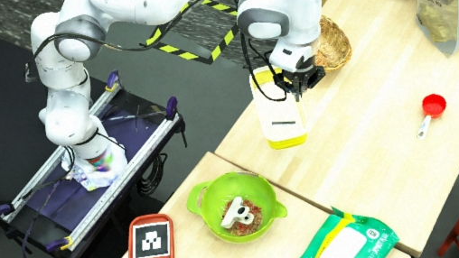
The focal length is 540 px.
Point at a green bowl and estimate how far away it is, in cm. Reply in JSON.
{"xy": [216, 204], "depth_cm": 138.3}
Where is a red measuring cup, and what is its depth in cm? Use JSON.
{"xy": [429, 107], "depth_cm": 147.2}
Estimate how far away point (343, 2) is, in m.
1.772
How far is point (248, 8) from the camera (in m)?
1.112
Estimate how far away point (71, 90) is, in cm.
143.0
